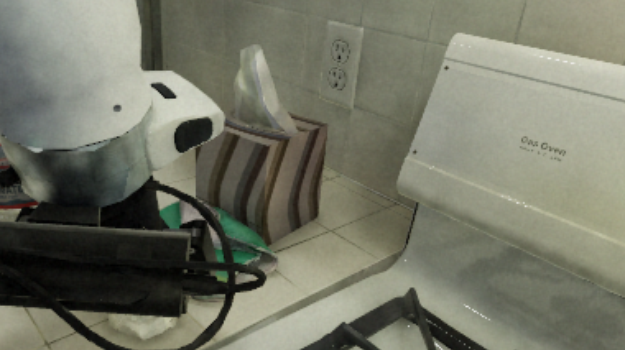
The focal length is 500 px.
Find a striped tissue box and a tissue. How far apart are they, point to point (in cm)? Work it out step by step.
Striped tissue box: at (288, 191), depth ≈ 57.7 cm
Tissue: at (252, 82), depth ≈ 56.1 cm
Difference in the image plane ≈ 12.8 cm
Depth difference = 57.7 − 56.1 = 1.6 cm
Straight-line distance = √(difference in the image plane² + depth difference²) = √(12.8² + 1.6²) = 12.9 cm
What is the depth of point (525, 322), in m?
0.50
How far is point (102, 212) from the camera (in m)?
0.31
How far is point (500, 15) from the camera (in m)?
0.54
